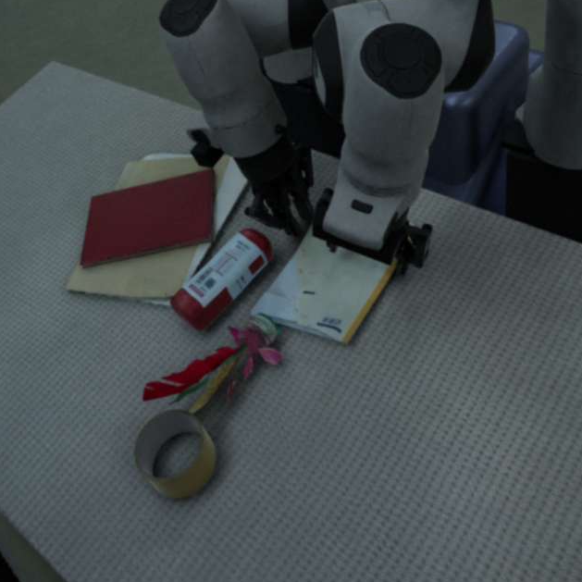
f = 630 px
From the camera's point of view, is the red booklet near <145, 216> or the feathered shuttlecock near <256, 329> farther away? the red booklet
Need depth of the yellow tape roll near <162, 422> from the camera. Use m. 0.742 m
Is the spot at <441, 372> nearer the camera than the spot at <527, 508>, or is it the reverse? the spot at <527, 508>
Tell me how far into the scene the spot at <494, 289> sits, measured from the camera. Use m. 0.770 m
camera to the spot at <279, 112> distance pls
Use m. 0.742 m
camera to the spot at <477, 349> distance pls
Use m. 0.732 m
